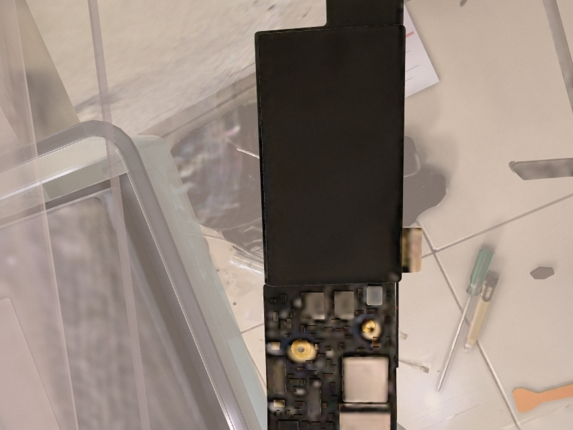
The real-world distance between the spot at pixel [285, 205] and the opened laptop chassis at [346, 95] is approximately 3 centimeters.
From the lens, the opened laptop chassis at [346, 95] is about 16 centimeters away.
The range from the camera to the spot at pixel [370, 324] is 18 centimeters.
